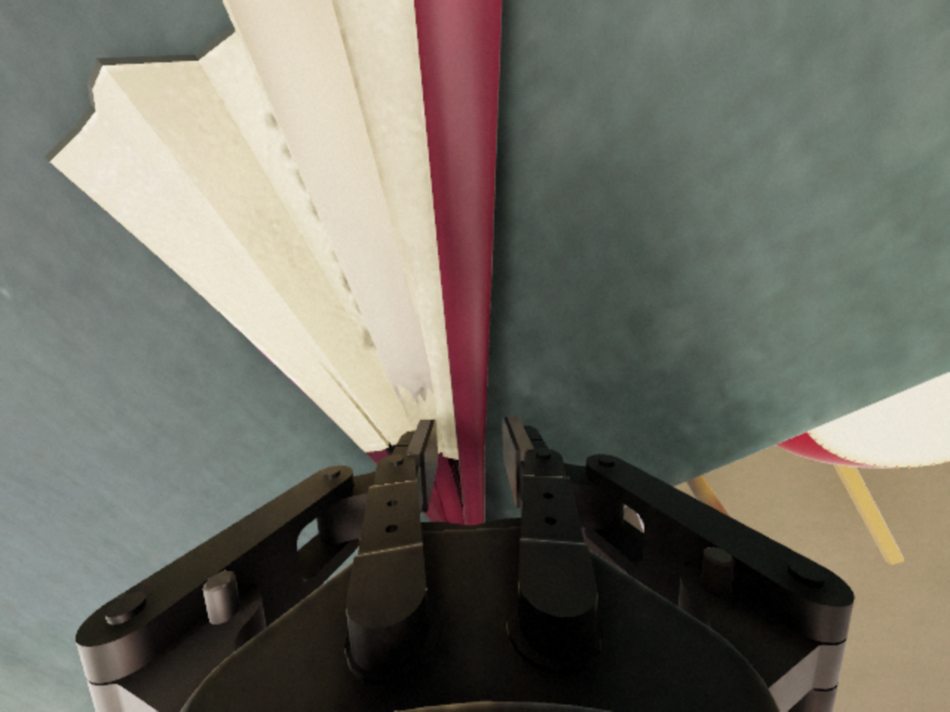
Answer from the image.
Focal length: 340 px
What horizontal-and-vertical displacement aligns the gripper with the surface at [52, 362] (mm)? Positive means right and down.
[-256, -23]
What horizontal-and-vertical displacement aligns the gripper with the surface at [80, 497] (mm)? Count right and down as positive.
[-299, 90]
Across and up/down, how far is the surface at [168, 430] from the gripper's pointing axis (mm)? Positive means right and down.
[-196, 23]
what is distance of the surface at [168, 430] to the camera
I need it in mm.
223
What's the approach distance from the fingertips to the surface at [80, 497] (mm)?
107
